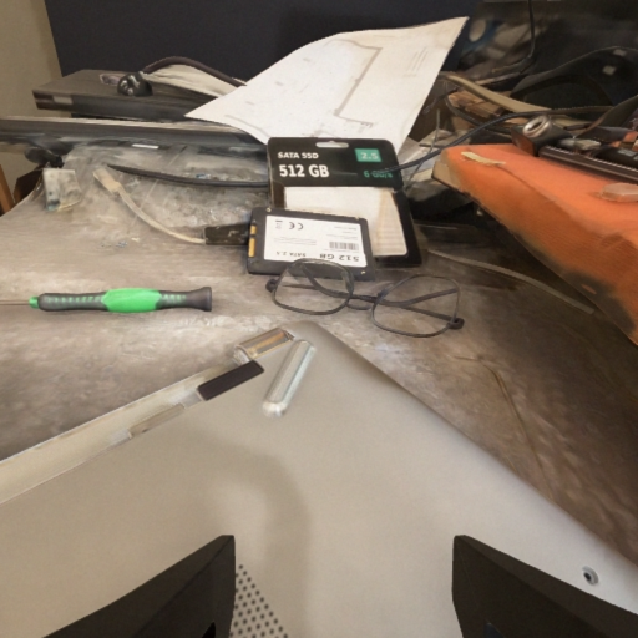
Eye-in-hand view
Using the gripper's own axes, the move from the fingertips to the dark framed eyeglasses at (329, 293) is 0.1 inches to the right, 2.1 inches up and 7.1 inches forward.
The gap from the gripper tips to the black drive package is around 12.4 inches.
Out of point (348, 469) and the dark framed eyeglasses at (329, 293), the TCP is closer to point (348, 469).
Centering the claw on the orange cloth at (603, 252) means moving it 4.8 inches to the right and 2.9 inches up.
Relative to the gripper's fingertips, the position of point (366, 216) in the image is higher.
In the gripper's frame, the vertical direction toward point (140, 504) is down.
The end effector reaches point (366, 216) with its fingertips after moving 1.5 inches to the right, 4.8 inches up and 10.6 inches forward.
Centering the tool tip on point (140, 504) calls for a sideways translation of 2.5 inches to the left.
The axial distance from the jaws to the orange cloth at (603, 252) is 3.8 inches.
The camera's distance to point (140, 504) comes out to 4.7 inches.
